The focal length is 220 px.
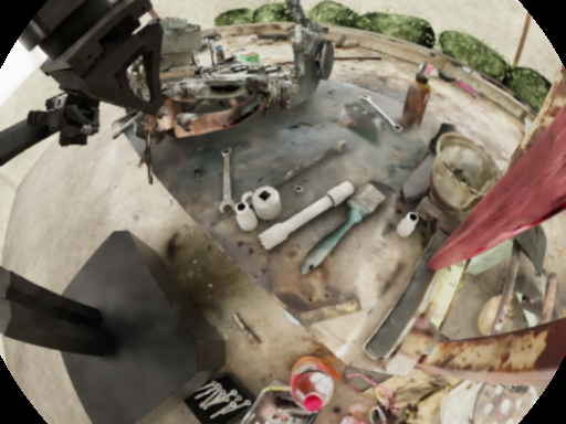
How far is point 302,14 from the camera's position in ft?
1.04

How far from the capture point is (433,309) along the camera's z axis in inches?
8.18

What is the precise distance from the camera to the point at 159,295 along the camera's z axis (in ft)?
1.71

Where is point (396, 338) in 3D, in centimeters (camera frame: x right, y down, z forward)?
(12.1, 13.5, 18.5)

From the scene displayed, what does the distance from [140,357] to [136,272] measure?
0.875ft

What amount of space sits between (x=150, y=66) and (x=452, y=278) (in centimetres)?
39.9

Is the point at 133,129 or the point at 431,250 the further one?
the point at 133,129

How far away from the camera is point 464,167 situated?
0.26 metres

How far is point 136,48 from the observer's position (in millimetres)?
88

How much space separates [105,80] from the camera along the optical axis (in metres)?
0.08

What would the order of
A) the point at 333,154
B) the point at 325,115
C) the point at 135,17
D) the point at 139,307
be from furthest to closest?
the point at 139,307 → the point at 325,115 → the point at 333,154 → the point at 135,17

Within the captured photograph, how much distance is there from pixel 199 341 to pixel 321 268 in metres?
0.42

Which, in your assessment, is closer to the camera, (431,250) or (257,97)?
(431,250)

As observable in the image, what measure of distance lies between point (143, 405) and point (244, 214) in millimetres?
629

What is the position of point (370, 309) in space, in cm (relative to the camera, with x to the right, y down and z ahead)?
(10.3, 11.4, 22.3)

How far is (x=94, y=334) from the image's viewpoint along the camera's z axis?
0.39m

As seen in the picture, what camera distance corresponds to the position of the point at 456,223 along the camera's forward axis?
241 mm
